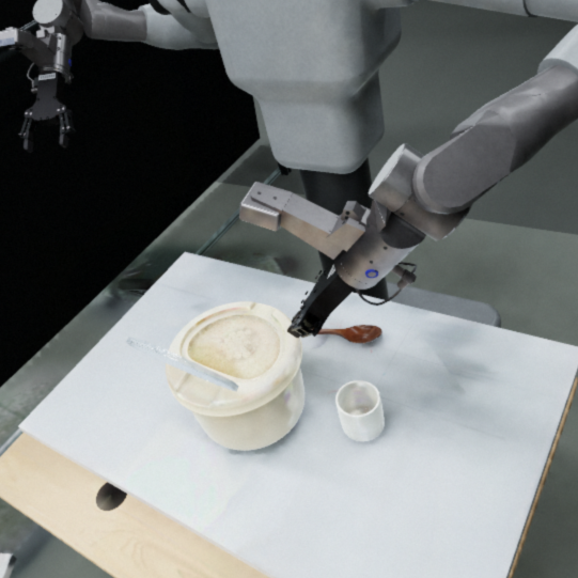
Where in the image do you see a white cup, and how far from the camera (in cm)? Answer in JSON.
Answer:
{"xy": [360, 410], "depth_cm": 90.9}

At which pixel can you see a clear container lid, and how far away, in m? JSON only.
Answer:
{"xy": [193, 376], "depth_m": 0.838}

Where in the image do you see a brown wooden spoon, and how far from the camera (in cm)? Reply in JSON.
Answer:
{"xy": [365, 336], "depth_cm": 102.0}

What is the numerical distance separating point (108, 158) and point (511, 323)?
5.003 feet

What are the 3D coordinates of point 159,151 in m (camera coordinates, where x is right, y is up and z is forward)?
(-0.542, 0.578, 2.450)

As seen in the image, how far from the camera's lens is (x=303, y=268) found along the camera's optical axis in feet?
7.412

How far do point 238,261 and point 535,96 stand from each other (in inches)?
73.26

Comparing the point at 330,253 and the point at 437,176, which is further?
the point at 330,253

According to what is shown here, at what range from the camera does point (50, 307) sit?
85.95 inches

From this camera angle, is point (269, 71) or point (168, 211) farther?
point (168, 211)

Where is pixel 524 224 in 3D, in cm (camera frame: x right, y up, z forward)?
(83.6, 23.1, 219.2)

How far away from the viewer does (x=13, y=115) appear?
5.937ft

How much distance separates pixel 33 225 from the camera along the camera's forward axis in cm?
200.3

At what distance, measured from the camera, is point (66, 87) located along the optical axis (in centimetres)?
195.4

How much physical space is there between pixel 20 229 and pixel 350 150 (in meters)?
1.400

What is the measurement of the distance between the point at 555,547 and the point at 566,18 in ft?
3.729

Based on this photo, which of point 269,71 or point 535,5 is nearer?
point 535,5

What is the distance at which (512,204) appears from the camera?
2.292 metres

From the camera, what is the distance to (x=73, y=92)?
198.3cm

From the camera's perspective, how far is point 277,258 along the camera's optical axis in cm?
234.2
